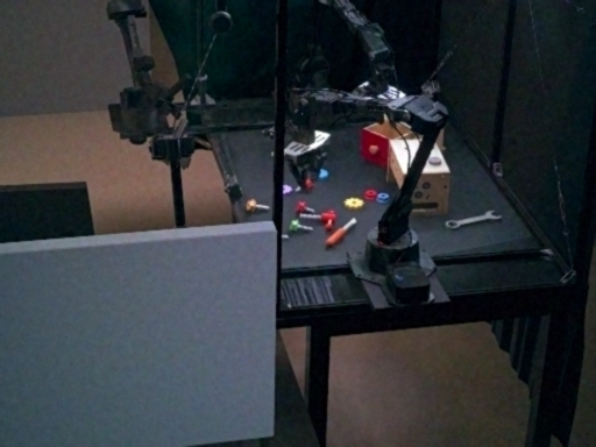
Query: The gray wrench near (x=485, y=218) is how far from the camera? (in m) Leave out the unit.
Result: 3.47
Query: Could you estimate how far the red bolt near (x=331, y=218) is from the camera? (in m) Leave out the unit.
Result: 3.43
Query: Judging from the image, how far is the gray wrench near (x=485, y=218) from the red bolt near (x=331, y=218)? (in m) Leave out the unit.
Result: 0.41
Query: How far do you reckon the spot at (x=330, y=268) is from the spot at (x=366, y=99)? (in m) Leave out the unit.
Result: 0.44
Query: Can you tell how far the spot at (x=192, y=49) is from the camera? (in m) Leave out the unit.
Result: 4.00
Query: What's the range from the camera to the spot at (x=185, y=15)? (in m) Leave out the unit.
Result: 3.94
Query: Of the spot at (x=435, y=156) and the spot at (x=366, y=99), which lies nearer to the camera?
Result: spot at (x=366, y=99)
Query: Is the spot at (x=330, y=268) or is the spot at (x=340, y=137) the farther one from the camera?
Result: spot at (x=340, y=137)
